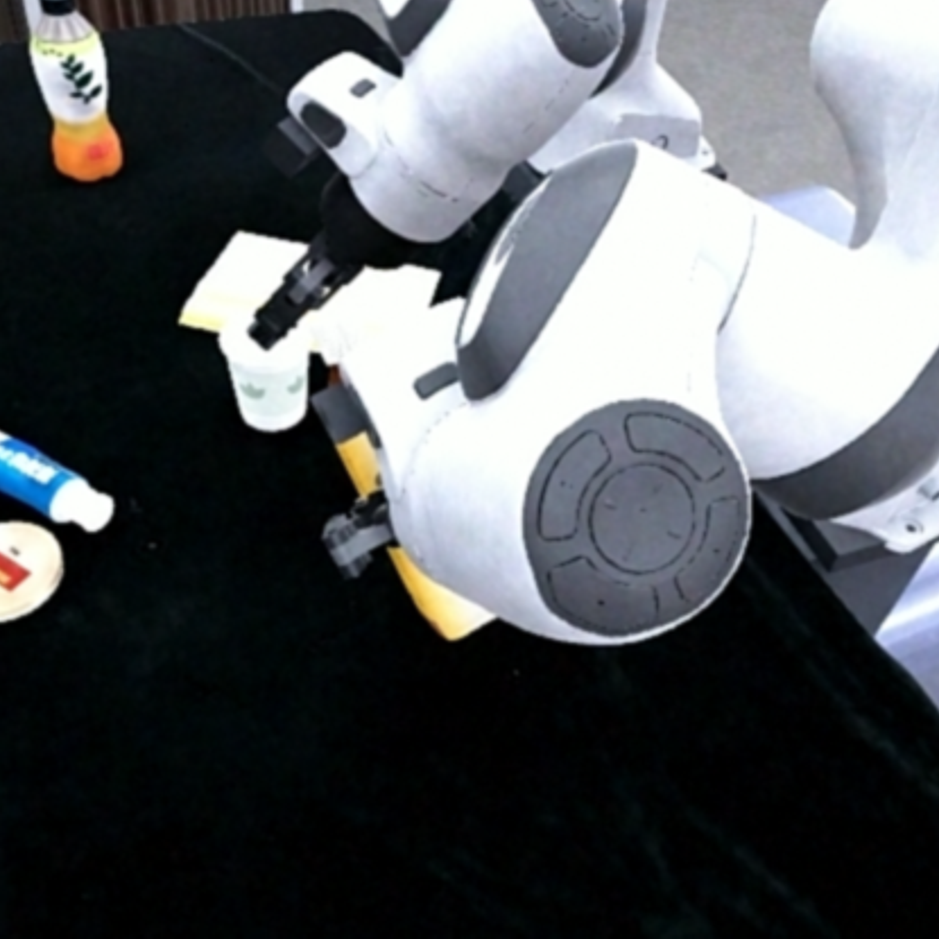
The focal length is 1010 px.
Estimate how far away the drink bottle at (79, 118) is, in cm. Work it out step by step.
True span ≈ 16.8 cm
Edge pixels: (59, 16), (92, 180)
Span in pixels = sqrt((92 - 59)^2 + (180 - 16)^2) = 167 px
Distance from the camera = focal length * true span / span in pixels = 1010 * 16.8 / 167 = 101.6 cm
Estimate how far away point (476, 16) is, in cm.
52.7
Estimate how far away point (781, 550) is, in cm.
78.0
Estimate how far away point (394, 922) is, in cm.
56.5
